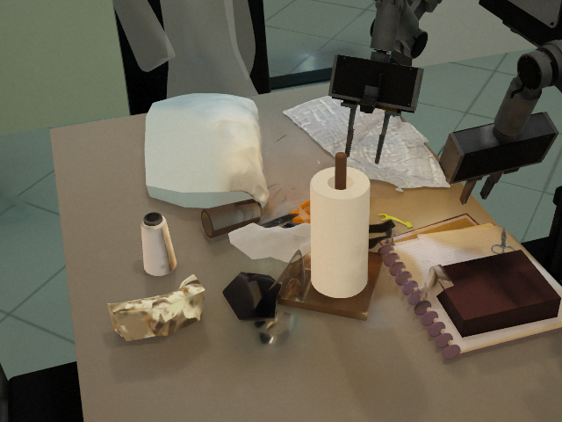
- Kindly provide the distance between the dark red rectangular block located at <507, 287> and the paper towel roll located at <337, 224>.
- 0.30 meters
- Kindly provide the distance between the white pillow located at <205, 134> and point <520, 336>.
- 0.74 meters
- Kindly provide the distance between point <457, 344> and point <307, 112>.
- 0.79 meters
